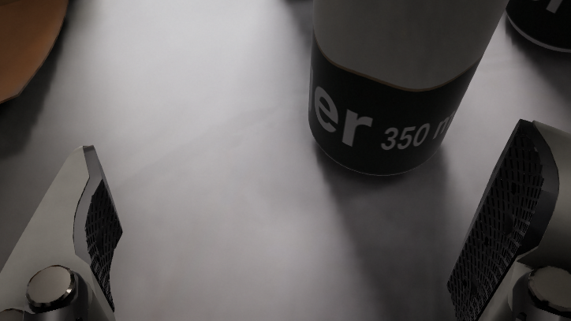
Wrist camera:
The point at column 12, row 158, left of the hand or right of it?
left
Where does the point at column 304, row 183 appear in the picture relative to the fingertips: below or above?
below
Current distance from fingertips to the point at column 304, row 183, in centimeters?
6.8 cm
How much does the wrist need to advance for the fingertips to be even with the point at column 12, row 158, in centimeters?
4.5 cm
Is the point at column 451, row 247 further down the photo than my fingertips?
yes
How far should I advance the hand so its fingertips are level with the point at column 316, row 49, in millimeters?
42 mm
